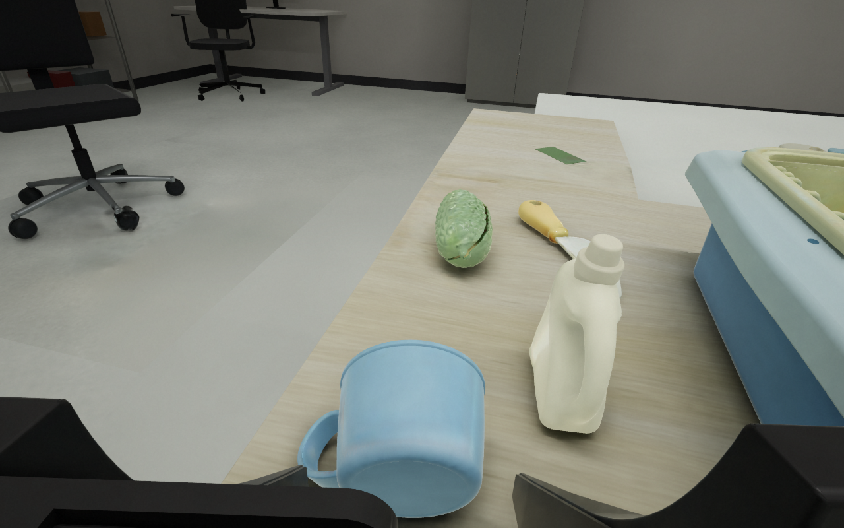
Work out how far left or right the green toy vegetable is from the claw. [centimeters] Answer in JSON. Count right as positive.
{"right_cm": 3.4}
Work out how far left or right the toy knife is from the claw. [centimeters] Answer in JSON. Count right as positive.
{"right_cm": 9.9}
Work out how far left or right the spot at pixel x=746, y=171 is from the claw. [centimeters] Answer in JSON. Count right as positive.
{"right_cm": 18.8}
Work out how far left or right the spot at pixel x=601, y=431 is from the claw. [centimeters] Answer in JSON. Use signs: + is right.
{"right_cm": 8.5}
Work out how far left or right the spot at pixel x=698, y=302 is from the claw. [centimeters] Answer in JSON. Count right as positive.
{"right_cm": 18.5}
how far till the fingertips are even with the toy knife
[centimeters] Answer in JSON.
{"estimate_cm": 23.9}
